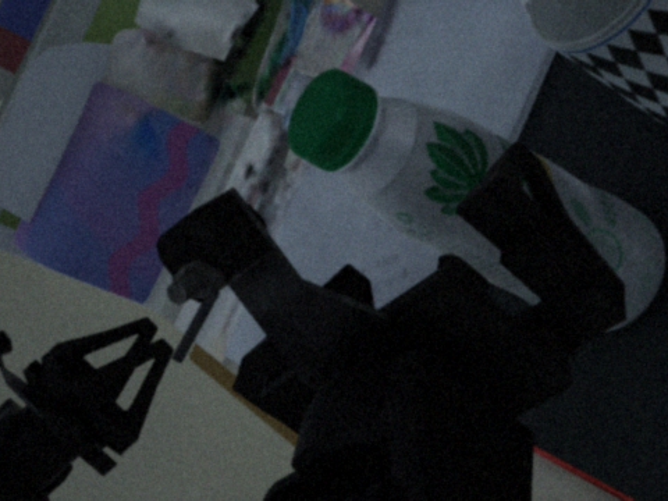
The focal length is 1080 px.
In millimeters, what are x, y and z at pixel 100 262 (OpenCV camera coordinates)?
(-190, 10, 884)

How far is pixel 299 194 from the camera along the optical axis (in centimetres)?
80.7

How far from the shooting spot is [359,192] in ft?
1.50

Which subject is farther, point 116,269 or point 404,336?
point 116,269

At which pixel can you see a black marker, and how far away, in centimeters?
[205,311], 85.6 centimeters

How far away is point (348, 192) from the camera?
75.6 cm

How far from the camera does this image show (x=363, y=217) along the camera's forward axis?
729 mm

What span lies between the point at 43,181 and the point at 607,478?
1.833 feet

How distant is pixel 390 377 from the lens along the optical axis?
34.5cm

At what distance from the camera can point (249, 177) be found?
0.87m

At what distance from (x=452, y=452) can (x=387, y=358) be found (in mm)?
49

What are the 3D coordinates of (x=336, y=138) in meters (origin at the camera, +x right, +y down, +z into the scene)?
(0.001, -0.044, 0.431)

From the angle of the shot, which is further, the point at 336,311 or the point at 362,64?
the point at 362,64

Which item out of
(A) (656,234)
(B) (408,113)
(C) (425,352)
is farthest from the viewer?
(A) (656,234)

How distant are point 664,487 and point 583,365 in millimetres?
81

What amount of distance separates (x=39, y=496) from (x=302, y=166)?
31.9cm

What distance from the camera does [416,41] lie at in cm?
76.0

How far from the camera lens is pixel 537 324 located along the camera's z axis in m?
0.38
